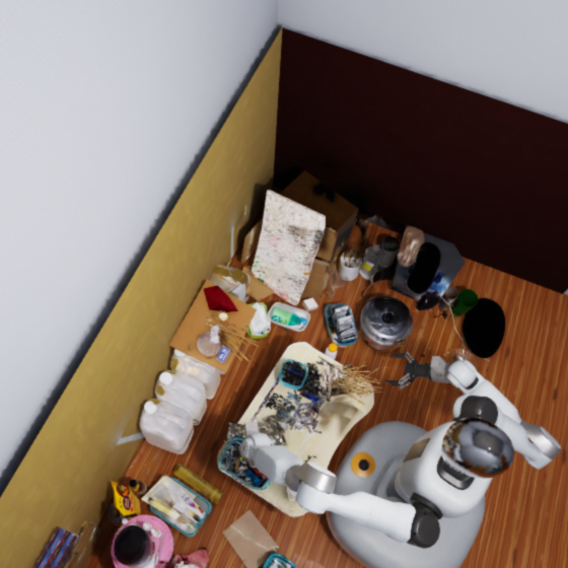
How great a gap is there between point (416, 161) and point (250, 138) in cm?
75.3

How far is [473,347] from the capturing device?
9.530 ft

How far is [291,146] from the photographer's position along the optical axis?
3011 mm

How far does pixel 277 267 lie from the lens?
2.938m

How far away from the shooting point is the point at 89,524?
233.1 centimetres

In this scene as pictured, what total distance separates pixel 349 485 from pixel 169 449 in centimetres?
76.2

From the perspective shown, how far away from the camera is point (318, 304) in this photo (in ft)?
9.957

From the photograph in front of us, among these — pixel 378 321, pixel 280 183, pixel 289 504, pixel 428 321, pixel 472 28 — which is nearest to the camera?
pixel 472 28

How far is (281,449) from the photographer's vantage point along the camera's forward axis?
6.311 ft

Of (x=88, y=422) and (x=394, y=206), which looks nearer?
(x=88, y=422)

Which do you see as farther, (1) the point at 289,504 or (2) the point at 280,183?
(2) the point at 280,183

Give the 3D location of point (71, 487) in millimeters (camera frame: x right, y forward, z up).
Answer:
(-701, 2062, -671)

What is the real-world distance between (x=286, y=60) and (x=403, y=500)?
5.784ft

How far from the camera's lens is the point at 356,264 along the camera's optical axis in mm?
2981

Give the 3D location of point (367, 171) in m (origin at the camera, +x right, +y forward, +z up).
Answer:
(0.395, 2.949, 0.529)

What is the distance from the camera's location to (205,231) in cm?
245.5

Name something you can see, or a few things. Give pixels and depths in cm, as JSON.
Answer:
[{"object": "white jerrycan", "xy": [169, 422], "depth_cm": 244.6}, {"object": "yellow soy sauce pouch", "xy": [125, 492], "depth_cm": 240.8}, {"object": "metal pot lid", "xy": [384, 321], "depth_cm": 283.4}, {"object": "grey-blue angular slab", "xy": [435, 277], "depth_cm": 305.1}, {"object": "speckled foam board", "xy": [277, 260], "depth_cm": 291.1}]

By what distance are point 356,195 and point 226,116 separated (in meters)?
1.010
